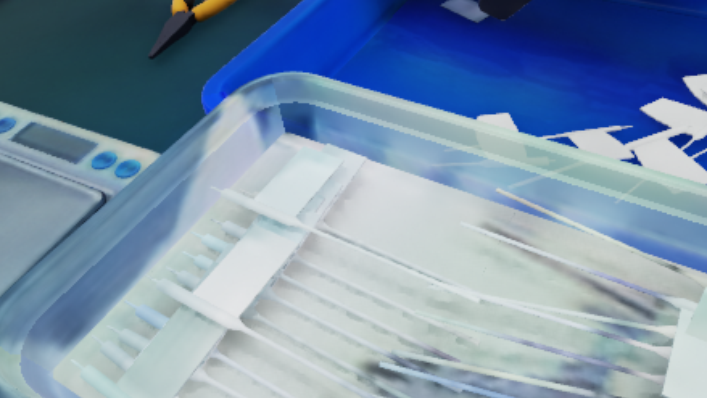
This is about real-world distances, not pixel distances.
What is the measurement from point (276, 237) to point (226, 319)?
27 millimetres

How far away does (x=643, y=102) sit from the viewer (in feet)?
0.84

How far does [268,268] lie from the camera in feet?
0.47

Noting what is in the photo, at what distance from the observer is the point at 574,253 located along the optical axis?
0.487 feet

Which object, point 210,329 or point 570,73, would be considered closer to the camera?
point 210,329

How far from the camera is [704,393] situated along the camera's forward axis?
110mm

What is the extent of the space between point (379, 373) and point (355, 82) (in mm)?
185

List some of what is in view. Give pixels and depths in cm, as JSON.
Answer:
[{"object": "white tabbed rod", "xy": [240, 282], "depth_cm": 14.2}, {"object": "yellow handled needle-nose pliers", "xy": [179, 24], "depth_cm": 33.4}]

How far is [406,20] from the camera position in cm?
32.4

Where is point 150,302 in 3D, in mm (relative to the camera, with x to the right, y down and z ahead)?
(-54, 27, 152)

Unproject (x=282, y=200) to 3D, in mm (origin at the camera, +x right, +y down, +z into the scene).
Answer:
(-20, 0, 161)

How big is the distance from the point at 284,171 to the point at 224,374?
6.1 cm

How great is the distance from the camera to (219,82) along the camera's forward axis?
9.69 inches

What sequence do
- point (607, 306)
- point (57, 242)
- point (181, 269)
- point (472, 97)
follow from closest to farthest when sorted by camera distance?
point (607, 306), point (181, 269), point (57, 242), point (472, 97)

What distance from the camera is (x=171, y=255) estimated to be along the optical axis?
162 mm

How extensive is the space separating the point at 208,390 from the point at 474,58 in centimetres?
22.0

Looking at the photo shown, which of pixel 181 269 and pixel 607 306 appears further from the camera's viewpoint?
pixel 181 269

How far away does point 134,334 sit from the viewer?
0.466ft
